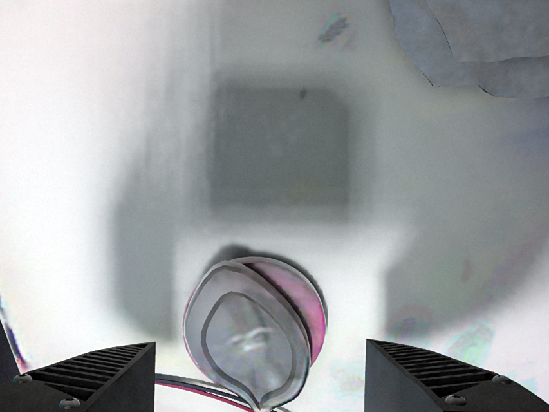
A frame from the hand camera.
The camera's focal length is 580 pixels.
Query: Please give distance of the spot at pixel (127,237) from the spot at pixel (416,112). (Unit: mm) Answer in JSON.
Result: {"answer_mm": 105}
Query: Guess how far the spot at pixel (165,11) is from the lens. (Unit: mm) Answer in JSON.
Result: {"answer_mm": 179}
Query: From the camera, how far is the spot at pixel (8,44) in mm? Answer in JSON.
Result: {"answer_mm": 180}
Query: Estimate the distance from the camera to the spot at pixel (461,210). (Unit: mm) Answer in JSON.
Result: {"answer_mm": 198}
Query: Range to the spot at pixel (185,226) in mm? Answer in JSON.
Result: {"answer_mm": 196}
